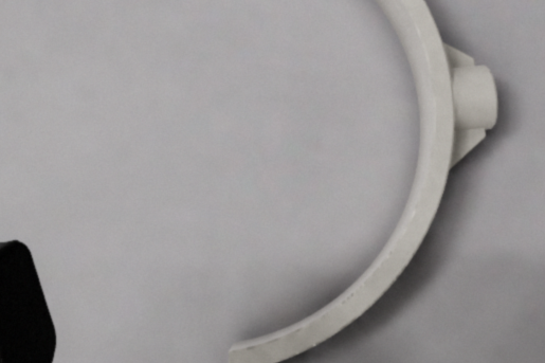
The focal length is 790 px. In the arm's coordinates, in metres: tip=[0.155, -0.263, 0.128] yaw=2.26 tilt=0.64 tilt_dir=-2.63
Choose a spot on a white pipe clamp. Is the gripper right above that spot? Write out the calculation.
White pipe clamp: at (455, 86)
Going straight down, the gripper lands at: (345, 261)
Error right in the picture ≈ 0.027 m
Error up in the picture ≈ 0.040 m
Picture right, in the arm's axes = (cos(yaw), sin(yaw)) = (cos(2.26), sin(2.26)) = (-0.636, 0.772)
Picture up, in the arm's axes = (-sin(yaw), cos(yaw)) = (-0.772, -0.636)
Move = error right × picture right + error up × picture up = 0.027 × (-0.636, 0.772) + 0.040 × (-0.772, -0.636) = (-0.048, -0.005) m
Goal = tip + move = (0.155, -0.263) + (-0.048, -0.005) = (0.107, -0.268) m
Length of the move = √((-0.048)² + (-0.005)²) = 0.048 m
Lined up (within 0.02 m)? 0.048 ≥ 0.02, so no
